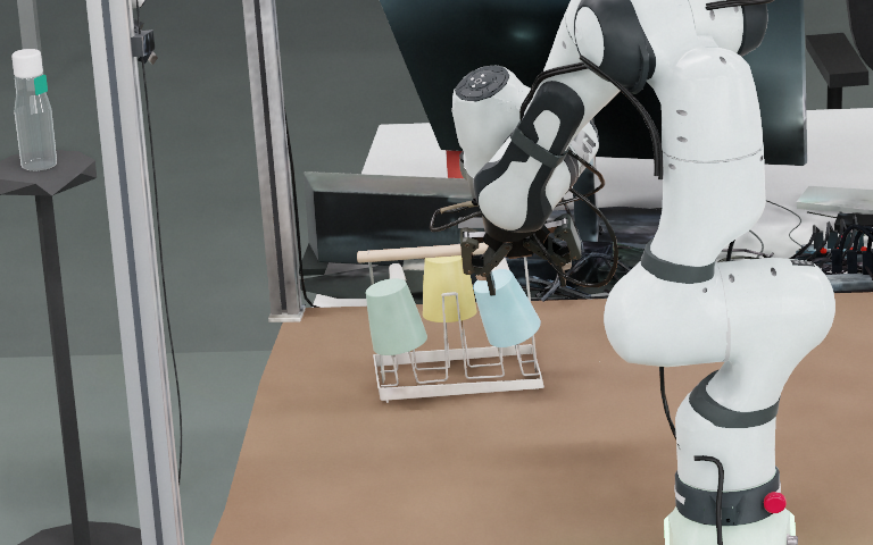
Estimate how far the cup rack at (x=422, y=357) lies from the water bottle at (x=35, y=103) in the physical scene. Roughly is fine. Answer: Approx. 1.2 metres
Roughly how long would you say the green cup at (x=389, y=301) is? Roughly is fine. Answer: Approx. 0.1 metres
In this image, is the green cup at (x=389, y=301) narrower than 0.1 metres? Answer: Yep
